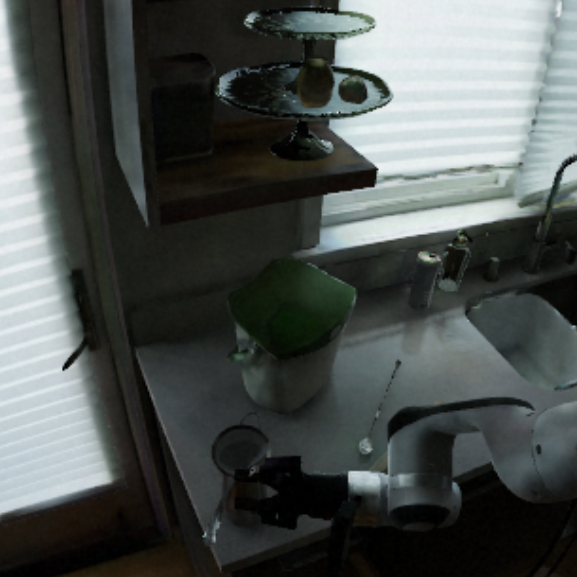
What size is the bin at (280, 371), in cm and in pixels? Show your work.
Real span ≈ 32.1 cm
Opposite edges: (257, 402), (304, 261)
Apparent span = √((304 − 257)² + (402 − 261)²) = 149 px
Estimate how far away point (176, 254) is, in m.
1.335
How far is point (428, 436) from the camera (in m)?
0.873
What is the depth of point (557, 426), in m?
0.641
